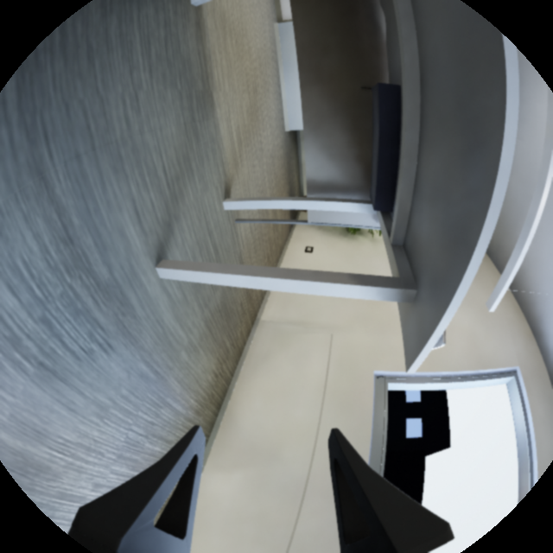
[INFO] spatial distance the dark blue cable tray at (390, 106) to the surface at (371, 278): 61.5 cm
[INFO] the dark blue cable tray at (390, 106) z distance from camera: 57.3 cm
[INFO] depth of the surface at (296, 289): 62.7 cm
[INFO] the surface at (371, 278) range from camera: 57.9 cm
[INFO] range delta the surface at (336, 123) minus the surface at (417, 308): 34.1 cm
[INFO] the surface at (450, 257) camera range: 34.9 cm
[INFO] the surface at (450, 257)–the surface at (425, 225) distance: 16.8 cm
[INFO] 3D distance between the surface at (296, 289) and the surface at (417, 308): 33.4 cm
